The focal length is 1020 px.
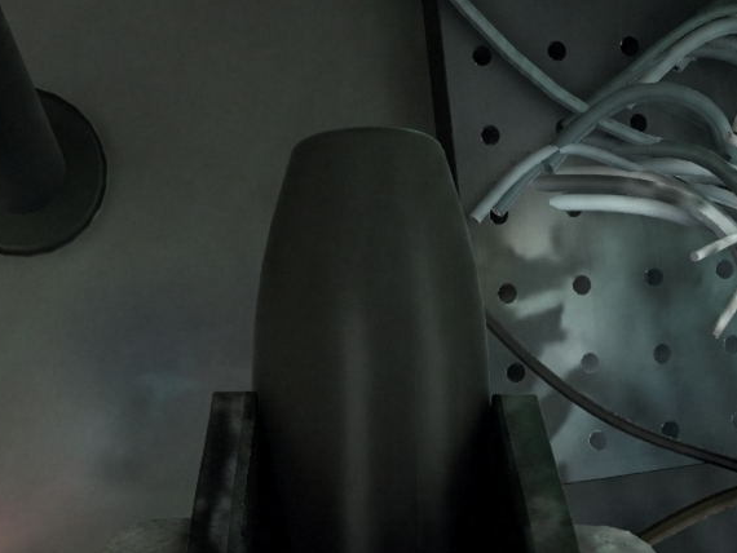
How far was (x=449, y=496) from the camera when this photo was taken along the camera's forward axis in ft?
0.489

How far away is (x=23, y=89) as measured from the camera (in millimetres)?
202

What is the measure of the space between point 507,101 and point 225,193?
95 mm

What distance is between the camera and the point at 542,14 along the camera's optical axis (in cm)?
33.3

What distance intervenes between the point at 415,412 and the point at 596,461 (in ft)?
0.652

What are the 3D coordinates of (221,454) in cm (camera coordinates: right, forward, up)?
(-2.1, 14.6, -2.6)

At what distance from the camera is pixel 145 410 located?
31.6 centimetres

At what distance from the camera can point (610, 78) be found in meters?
0.337

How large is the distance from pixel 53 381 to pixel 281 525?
18.1 centimetres

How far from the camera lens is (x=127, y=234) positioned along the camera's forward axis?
0.317 metres

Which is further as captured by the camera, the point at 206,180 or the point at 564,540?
the point at 206,180

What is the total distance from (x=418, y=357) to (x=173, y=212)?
7.37 inches

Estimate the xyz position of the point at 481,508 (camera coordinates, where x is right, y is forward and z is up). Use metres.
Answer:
(0.017, 0.154, -0.035)

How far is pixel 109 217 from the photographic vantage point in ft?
1.036

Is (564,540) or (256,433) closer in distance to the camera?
(564,540)

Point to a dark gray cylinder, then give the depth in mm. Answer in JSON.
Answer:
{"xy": [365, 268], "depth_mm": 151}

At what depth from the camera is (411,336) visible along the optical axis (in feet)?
0.490

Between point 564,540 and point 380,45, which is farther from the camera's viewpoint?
point 380,45
